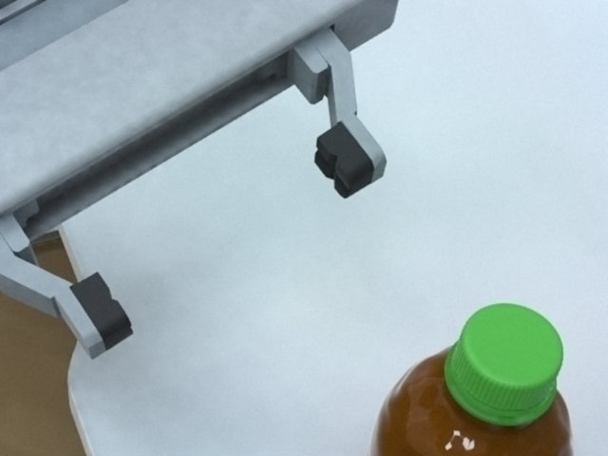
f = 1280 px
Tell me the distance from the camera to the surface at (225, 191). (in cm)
67.1
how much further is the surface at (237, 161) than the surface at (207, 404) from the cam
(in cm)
9.7
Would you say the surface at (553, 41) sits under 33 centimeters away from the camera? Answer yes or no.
no
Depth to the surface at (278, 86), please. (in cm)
42.2
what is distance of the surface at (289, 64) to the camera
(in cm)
41.5
